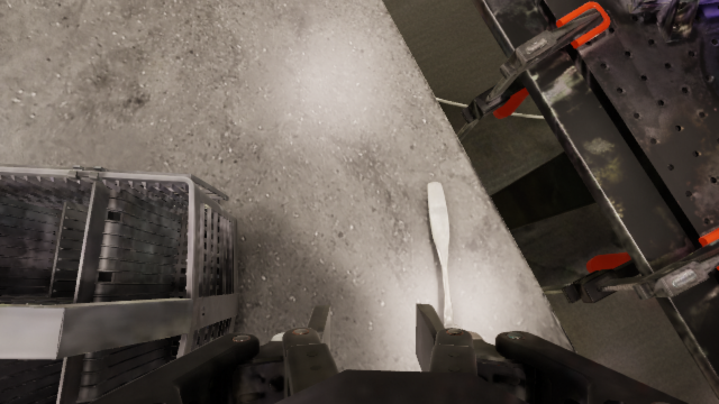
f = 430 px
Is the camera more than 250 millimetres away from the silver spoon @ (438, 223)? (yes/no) Yes.
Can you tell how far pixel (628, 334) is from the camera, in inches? About 50.6 inches.
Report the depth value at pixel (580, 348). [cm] About 127.4 centimetres.
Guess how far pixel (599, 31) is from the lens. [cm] About 36.7 centimetres.
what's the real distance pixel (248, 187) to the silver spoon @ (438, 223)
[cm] About 15.9 centimetres.
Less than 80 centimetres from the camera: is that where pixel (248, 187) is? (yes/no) Yes.
